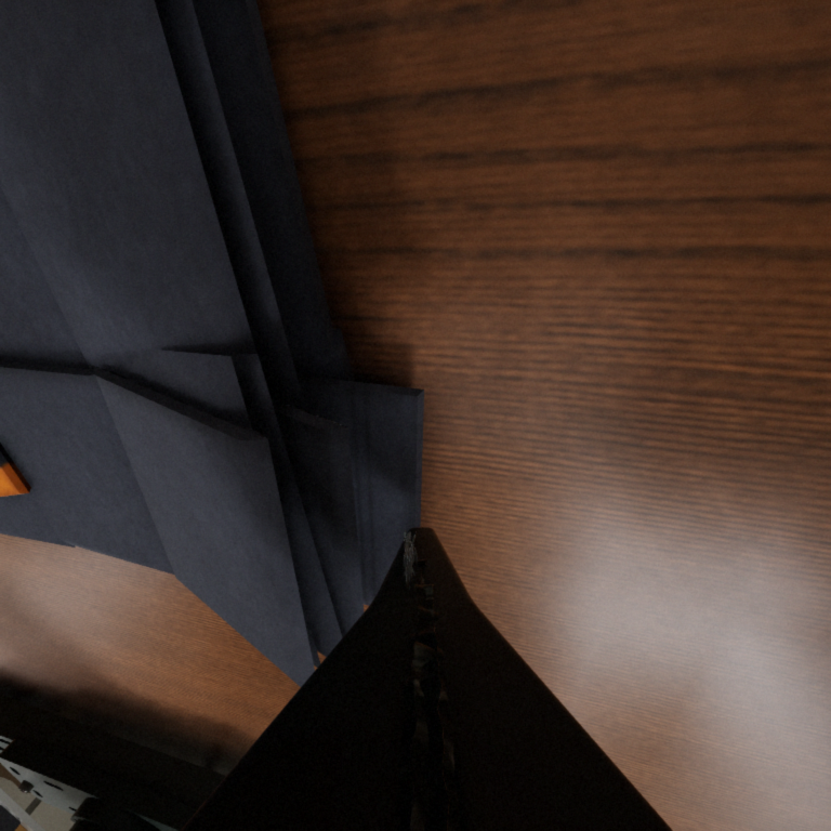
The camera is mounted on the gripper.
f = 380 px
How deep is the spot at <338, 5> relative to the fingertips, in the gripper's pointing direction?
2.6 cm.

The spot at <471, 379> sideways from the fingers: how far?
Right 1.3 cm.

Give the up/down error between the gripper's forward axis and the spot at <338, 5>, measured in the wrist camera view.
Up 11.3 cm.

Euclidean distance, fingertips → the spot at <189, 342>?
7.5 cm.

How far must the arm move sideways so the gripper is aligned with the spot at <338, 5>?
Left 1.7 cm.

Given the gripper's current pointing direction, how far ahead of the fingertips is the spot at <471, 379>?
2.0 cm.

vertical offset, wrist-cam image, gripper line to the spot at <471, 379>
Up 3.9 cm.

